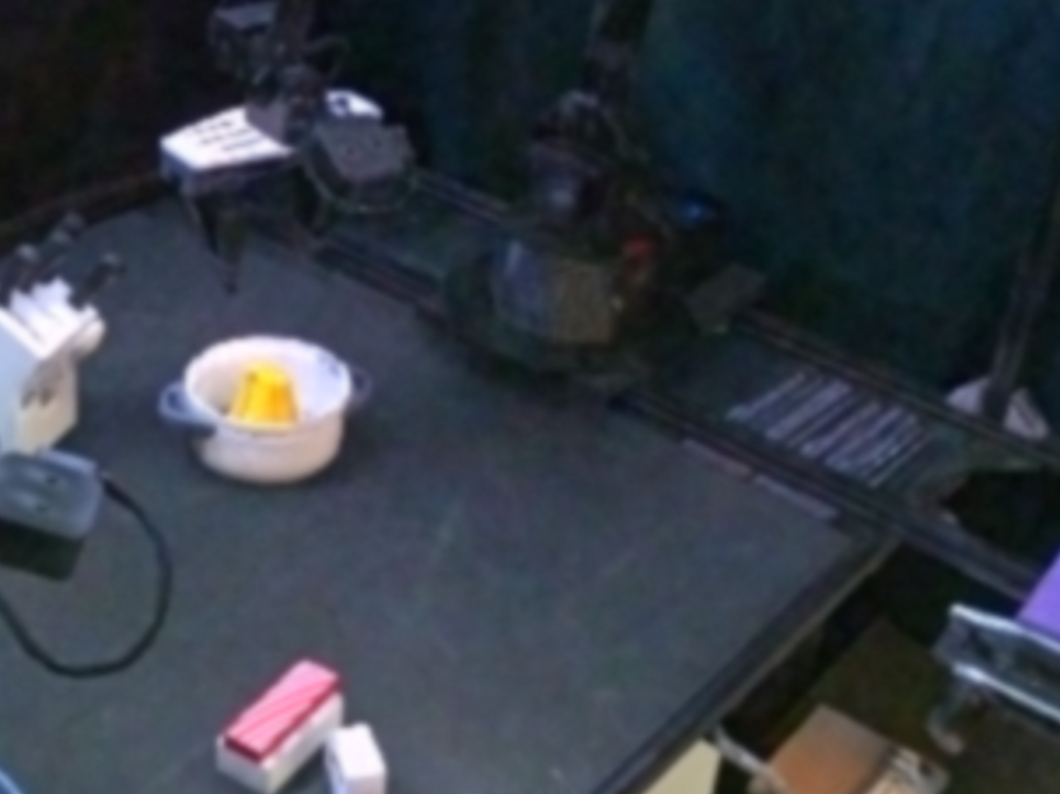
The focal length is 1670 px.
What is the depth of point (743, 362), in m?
1.402
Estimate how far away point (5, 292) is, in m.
1.095
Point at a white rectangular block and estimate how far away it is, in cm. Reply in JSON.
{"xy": [327, 715], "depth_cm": 95.2}
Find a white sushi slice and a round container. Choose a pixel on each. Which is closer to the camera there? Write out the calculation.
White sushi slice: at (351, 750), depth ≈ 90.3 cm
Round container: at (320, 438), depth ≈ 117.1 cm
Depths: 90.3 < 117.1
Answer: white sushi slice
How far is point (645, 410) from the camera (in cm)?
130.7
